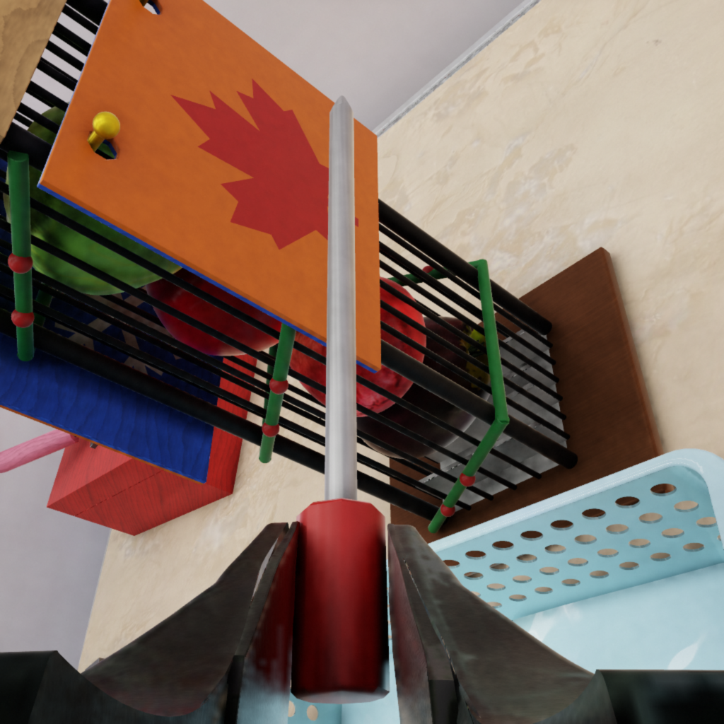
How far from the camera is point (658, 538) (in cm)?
31.0

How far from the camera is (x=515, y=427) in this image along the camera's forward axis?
363 millimetres

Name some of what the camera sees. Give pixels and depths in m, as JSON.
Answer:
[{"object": "black barred tower", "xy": [532, 445], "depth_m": 0.373}, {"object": "rod", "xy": [351, 661], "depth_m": 0.131}]

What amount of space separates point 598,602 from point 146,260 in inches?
9.76

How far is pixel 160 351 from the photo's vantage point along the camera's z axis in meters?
0.373

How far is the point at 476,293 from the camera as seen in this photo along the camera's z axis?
401mm

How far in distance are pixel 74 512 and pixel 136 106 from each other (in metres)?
0.559

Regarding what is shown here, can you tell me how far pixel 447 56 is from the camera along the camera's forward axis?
72.0 cm

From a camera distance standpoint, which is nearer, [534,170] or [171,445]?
[171,445]

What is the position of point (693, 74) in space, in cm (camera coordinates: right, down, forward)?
(19.4, -16.9, 45.8)

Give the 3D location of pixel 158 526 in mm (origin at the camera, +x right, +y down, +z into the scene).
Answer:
(-194, 157, 745)

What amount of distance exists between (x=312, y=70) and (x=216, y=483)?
39.3 cm

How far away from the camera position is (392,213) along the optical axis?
0.375 meters

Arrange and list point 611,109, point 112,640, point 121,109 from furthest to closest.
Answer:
point 112,640, point 611,109, point 121,109

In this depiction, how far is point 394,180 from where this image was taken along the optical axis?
680 millimetres

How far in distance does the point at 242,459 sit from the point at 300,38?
0.383m

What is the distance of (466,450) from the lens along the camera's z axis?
0.453m

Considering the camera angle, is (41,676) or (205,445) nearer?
(41,676)
